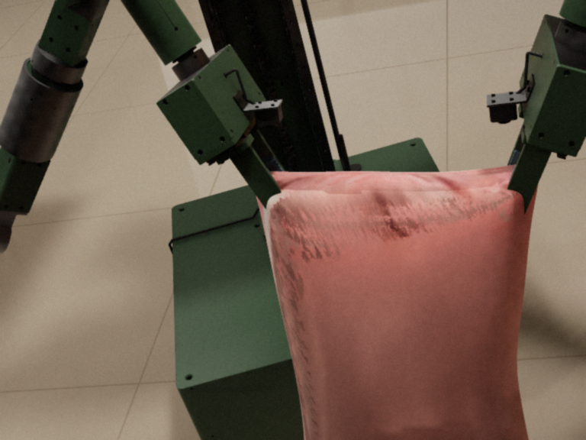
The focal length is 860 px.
Pixel x=259, y=273 — depth?
Answer:
145.3 centimeters
Which of pixel x=514, y=321 and pixel x=583, y=213 is at the front, depth-wise?
Answer:
Pixel x=514, y=321
What's the as-the-crow-flies distance from pixel x=583, y=213 to pixel x=36, y=141?
Answer:
124.6 centimeters
How far apart are pixel x=571, y=100 and pixel x=259, y=273 in real space, point to point?
Answer:
83.7 centimeters
depth from camera for pixel x=36, y=141
Answer:
85.0 centimeters
Give me the range from the camera to pixel x=331, y=431.
Answer:
95.4 centimeters
